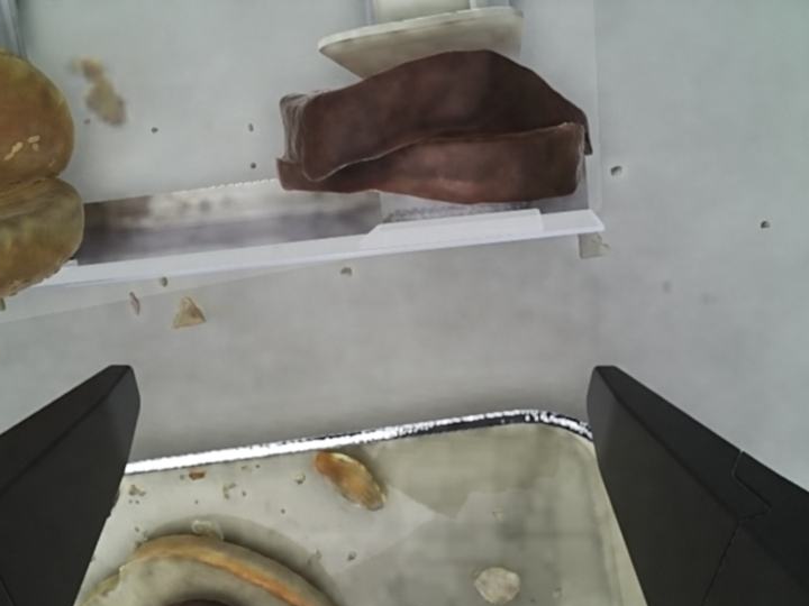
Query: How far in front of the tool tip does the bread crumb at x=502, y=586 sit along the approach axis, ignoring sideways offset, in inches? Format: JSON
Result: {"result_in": 0.9}
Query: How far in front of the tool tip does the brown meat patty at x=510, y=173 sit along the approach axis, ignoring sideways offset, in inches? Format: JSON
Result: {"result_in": 1.0}
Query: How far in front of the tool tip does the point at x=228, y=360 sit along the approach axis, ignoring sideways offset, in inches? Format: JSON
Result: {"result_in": 2.6}
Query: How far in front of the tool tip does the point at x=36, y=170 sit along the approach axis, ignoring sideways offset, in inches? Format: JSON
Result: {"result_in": 2.4}
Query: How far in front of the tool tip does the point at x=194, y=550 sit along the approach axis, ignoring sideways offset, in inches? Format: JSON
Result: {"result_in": 1.3}
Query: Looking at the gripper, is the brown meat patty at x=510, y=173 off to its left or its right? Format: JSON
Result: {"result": "right"}
